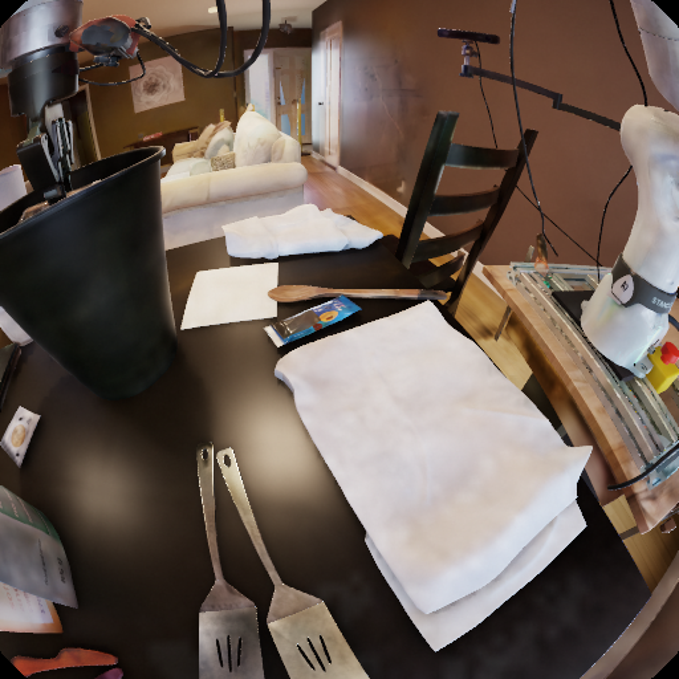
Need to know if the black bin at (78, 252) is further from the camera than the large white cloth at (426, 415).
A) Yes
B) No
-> B
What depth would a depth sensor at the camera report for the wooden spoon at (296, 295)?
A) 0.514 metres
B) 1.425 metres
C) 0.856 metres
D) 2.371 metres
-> A
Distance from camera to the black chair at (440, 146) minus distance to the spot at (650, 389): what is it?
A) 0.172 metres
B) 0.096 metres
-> A
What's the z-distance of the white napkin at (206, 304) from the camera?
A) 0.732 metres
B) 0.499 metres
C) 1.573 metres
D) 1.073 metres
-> B
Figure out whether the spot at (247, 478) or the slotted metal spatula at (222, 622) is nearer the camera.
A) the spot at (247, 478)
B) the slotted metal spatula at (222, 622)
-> B
